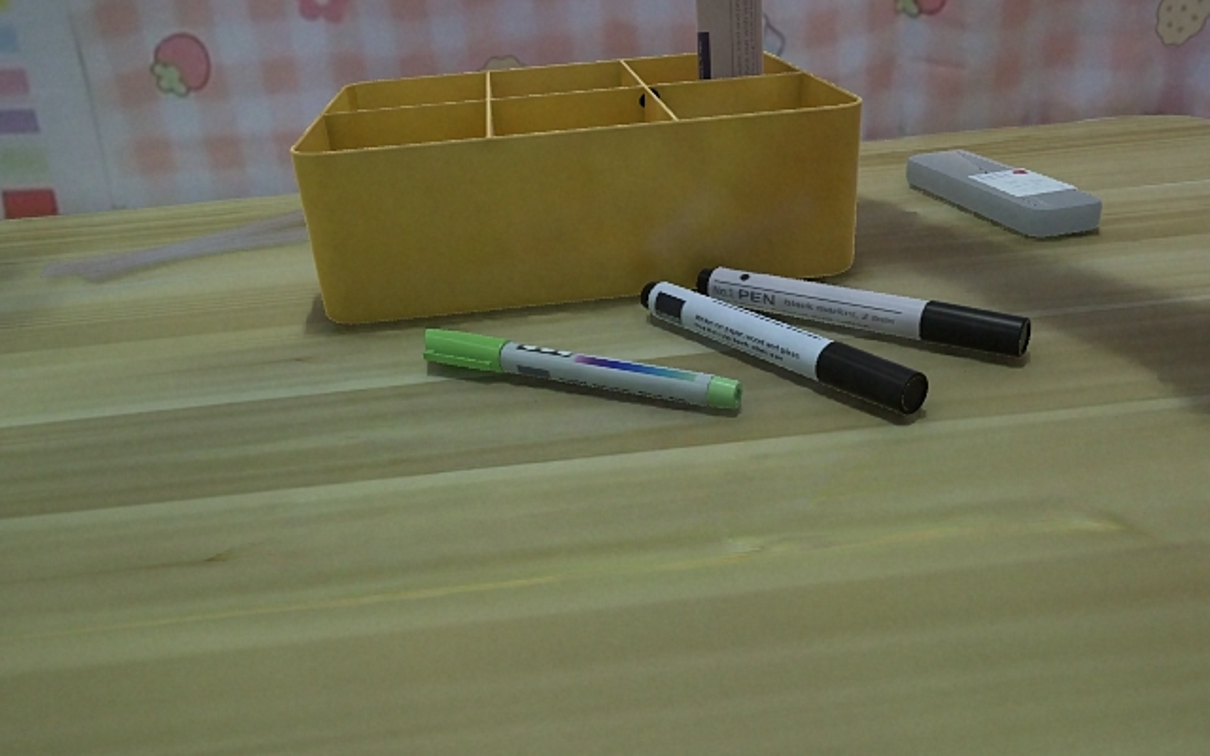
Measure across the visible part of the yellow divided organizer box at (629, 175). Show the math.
Actual span ≈ 25.2 cm
Endpoints: (302, 208), (860, 152)
Apparent span = √((860 − 302)² + (208 − 152)²) = 561 px
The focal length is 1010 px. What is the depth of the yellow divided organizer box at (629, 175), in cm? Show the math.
Depth = focal length × actual span ÷ apparent span = 1010 × 25.2 ÷ 561 = 45.4 cm
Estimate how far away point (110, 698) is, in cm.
25.1
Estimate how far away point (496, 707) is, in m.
0.24
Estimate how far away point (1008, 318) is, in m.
0.39
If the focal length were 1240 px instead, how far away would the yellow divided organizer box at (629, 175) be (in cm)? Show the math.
Depth = focal length × actual span ÷ apparent span = 1240 × 25.2 ÷ 561 = 55.7 cm
